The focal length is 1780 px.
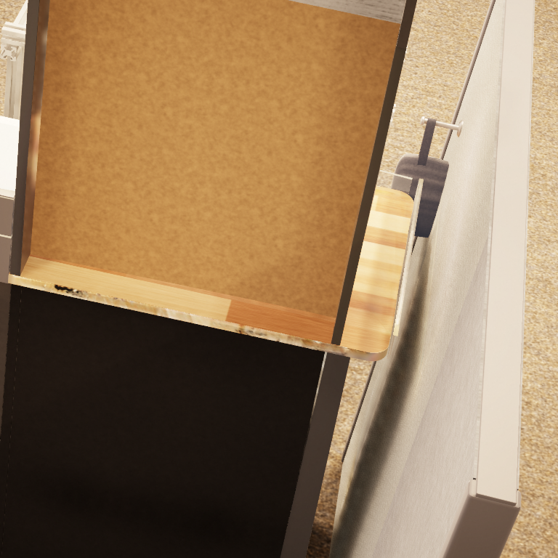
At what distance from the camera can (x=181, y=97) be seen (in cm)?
169.6

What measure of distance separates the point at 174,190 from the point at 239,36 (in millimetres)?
192

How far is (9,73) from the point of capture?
2.25 m

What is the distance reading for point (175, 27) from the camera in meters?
1.65

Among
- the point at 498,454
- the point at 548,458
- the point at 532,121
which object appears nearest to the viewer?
the point at 498,454

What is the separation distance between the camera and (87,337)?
6.083ft

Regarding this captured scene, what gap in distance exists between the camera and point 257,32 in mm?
1641

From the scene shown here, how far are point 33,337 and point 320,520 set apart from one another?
621mm

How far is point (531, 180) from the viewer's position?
3.04 m

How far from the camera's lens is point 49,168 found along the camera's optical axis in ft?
5.80

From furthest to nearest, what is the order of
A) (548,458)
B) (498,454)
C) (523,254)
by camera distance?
(548,458) > (523,254) > (498,454)

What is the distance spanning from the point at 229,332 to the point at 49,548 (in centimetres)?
41.0

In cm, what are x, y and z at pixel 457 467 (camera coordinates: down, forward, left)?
(14.9, 140.8, -14.1)

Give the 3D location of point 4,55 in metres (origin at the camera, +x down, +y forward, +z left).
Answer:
(-0.275, 2.189, 0.337)

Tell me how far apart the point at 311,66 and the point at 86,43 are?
0.21 m

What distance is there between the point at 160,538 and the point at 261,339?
1.076ft

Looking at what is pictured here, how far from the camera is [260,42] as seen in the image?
1.65m

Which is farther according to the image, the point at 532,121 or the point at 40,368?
the point at 532,121

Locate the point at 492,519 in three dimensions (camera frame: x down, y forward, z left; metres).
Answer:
(0.178, 1.315, -0.158)

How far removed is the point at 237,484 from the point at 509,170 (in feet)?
1.69

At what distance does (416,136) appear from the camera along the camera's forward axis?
121.76 inches

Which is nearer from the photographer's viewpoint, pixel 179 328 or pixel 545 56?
pixel 179 328

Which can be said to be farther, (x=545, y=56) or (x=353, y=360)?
(x=545, y=56)
